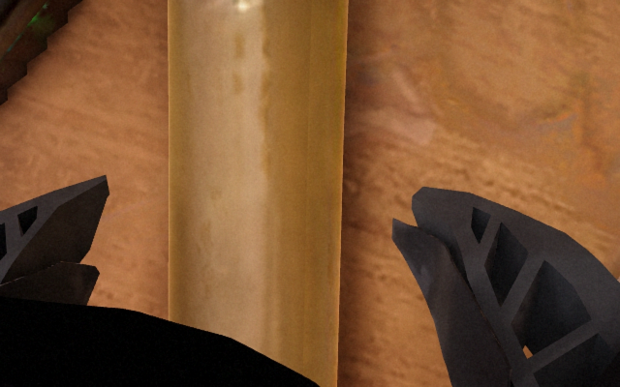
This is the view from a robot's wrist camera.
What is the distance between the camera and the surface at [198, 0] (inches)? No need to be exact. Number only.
6
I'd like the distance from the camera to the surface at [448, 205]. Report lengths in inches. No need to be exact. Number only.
5
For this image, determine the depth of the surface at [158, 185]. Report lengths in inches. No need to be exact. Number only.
8
